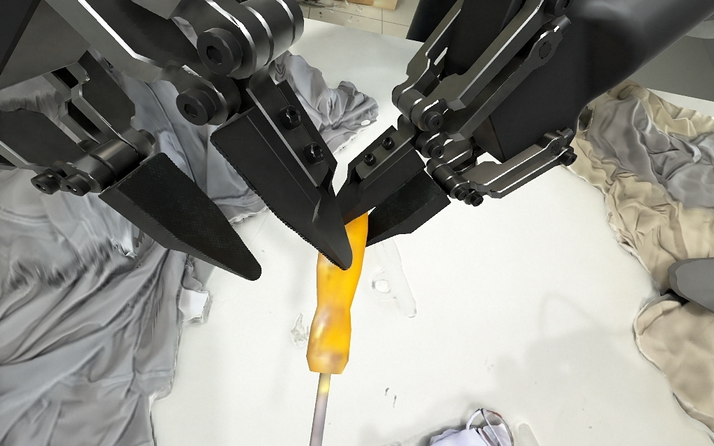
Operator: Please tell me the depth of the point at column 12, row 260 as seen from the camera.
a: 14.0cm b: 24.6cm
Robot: b
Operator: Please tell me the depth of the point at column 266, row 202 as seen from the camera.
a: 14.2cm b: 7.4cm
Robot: b
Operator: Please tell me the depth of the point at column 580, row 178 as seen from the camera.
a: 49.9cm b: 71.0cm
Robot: a
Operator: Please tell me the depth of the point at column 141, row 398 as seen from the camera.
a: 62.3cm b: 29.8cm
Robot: b
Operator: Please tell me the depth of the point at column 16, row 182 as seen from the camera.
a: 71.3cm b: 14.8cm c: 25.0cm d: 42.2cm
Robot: c
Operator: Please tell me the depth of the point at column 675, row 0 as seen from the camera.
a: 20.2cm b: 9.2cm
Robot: b
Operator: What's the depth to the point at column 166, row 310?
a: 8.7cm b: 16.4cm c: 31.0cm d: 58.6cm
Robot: c
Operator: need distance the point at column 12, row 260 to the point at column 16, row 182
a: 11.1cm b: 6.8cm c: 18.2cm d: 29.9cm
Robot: b
